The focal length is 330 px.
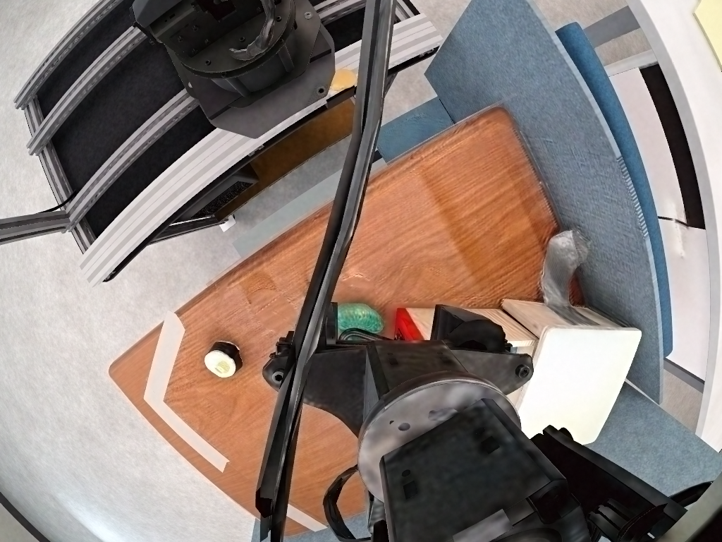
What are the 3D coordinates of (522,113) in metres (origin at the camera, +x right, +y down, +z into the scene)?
(0.166, -0.163, 0.282)

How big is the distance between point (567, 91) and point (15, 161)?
5.838ft

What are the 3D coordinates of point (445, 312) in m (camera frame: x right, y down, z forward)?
(0.040, 0.020, 0.152)

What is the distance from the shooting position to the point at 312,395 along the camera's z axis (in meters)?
0.108

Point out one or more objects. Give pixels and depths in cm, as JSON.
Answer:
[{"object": "drawer cabinet", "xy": [596, 358], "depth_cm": 25.6}]

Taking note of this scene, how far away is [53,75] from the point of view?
0.261 m

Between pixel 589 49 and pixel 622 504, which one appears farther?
pixel 589 49

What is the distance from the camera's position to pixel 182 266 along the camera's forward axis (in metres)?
0.953

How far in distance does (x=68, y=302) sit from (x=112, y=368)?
3.428ft

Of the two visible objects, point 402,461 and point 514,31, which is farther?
point 514,31

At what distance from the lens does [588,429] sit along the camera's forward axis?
28.0 cm

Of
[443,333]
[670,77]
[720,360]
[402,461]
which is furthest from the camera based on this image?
[720,360]

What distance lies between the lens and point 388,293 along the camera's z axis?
330mm

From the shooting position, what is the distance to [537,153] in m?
0.307

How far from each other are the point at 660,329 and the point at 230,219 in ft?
3.104

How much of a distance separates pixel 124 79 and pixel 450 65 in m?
0.417

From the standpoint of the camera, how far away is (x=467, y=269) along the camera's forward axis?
1.086ft

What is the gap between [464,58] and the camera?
0.307 metres
